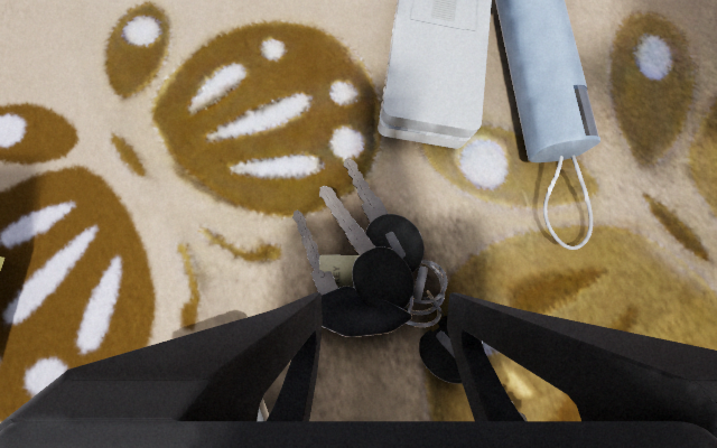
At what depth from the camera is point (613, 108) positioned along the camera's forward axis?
170mm

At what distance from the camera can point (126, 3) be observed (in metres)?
0.173

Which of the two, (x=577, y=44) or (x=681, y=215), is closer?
(x=681, y=215)

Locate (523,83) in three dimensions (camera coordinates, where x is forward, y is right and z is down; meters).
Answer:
(0.157, 0.086, -0.073)

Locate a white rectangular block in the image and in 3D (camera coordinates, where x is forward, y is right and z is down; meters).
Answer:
(440, 81), at (0.148, 0.041, -0.071)

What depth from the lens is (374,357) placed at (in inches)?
5.46

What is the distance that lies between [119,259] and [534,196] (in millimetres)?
215

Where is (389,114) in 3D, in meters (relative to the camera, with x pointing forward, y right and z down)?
(0.143, 0.015, -0.052)

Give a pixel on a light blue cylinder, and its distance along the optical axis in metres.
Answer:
(530, 38), 0.153 metres

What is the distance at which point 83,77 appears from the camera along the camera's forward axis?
16.0cm

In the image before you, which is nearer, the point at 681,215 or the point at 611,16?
the point at 681,215

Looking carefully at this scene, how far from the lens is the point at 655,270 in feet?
0.489

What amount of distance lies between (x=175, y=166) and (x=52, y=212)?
68 millimetres

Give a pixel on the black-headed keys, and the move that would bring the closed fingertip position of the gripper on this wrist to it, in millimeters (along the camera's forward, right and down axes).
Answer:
(374, 276), offset (27, -2, -7)

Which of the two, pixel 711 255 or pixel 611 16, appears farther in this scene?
pixel 611 16

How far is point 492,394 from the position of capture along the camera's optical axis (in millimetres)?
82

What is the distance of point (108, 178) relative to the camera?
0.152m

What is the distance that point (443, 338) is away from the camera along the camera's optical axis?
0.143 metres

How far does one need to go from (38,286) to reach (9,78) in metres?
0.121

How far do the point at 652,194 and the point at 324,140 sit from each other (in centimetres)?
17.5
